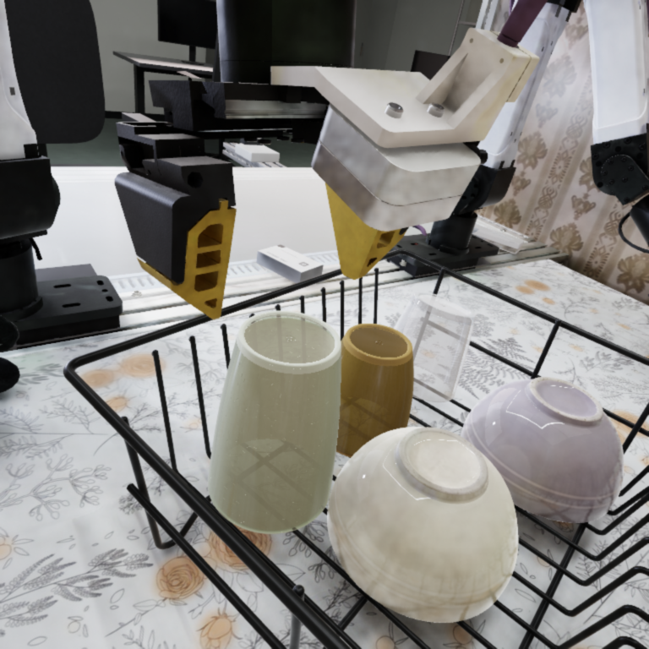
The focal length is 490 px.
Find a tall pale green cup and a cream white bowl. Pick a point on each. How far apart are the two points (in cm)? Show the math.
Tall pale green cup: at (298, 368), depth ≈ 24.3 cm
Cream white bowl: at (404, 519), depth ≈ 25.3 cm
Offset in the image plane ≈ 9.6 cm
Depth offset = 25.3 - 24.3 = 1.0 cm
Distance = √(offset in the image plane² + depth offset²) = √(9.6² + 1.0²) = 9.7 cm
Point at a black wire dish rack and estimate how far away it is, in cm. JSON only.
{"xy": [319, 627], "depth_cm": 15.8}
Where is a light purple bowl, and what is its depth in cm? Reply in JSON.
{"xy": [517, 428], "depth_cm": 33.5}
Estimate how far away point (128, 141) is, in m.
0.21
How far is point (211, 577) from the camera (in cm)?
22.2
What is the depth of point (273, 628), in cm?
26.9
